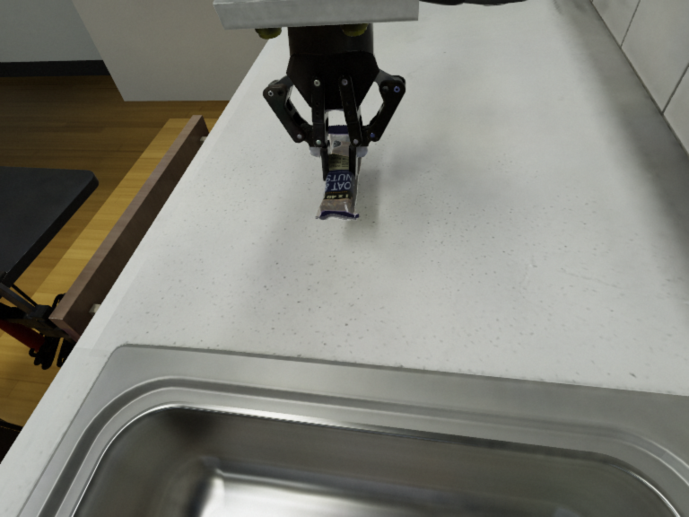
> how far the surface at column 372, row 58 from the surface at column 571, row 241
approximately 26.7 cm
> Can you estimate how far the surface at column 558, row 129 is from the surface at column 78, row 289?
approximately 64.1 cm
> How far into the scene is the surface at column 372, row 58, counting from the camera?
approximately 36.2 cm
